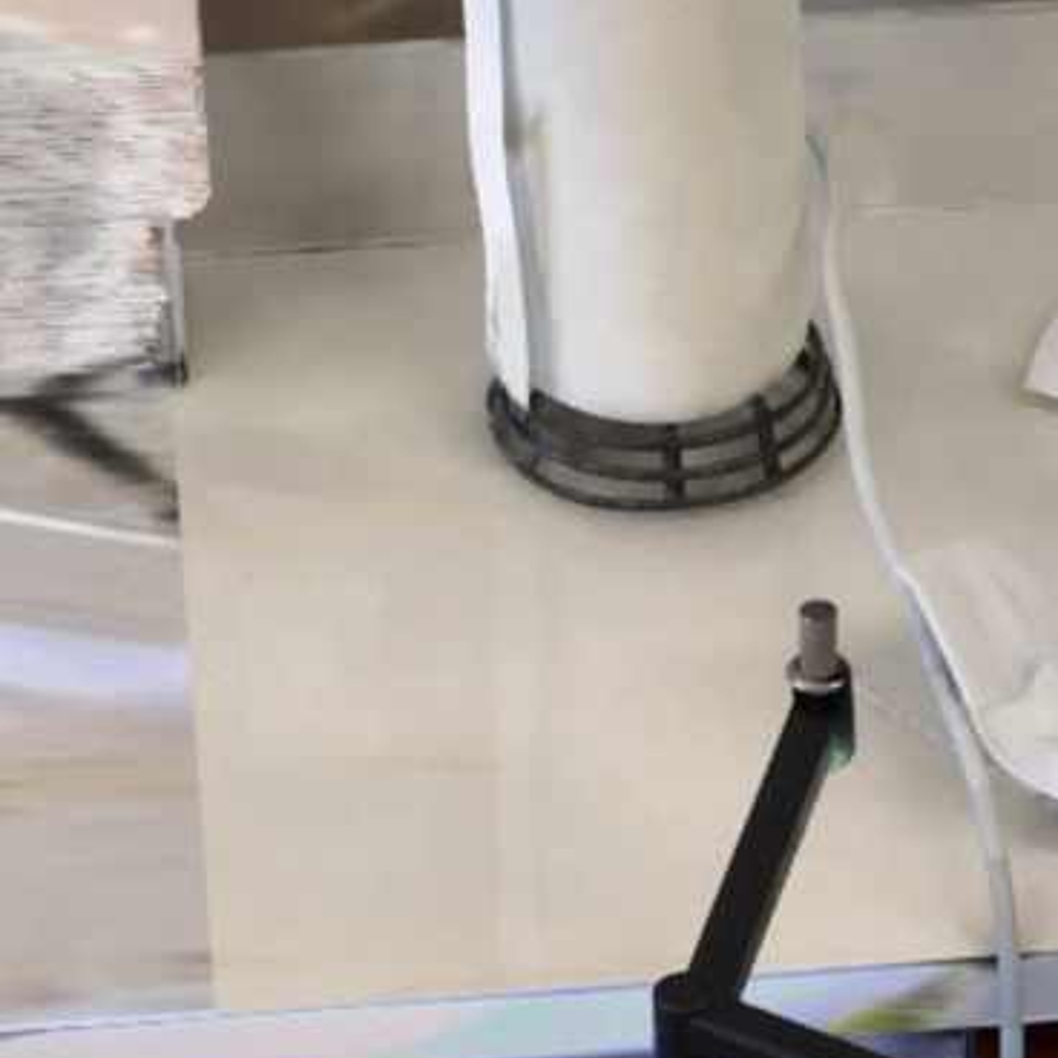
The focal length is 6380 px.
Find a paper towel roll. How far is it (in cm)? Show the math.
Pixel: (691, 268)
Endpoints: (474, 167), (804, 154)
Size in the image = sqrt((804 - 474)^2 + (167 - 154)^2) = 330 px
Real size ≈ 15.0 cm
Depth = focal length * real size / size in the image = 6380 * 15.0 / 330 = 290.0 cm
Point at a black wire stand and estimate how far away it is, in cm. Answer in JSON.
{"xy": [671, 478], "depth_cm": 294.2}
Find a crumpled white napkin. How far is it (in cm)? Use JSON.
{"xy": [1039, 700], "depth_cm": 275.9}
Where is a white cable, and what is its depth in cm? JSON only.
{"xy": [970, 769], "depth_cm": 271.8}
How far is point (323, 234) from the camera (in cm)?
313.9
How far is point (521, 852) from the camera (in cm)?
275.0
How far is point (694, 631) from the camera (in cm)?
288.2
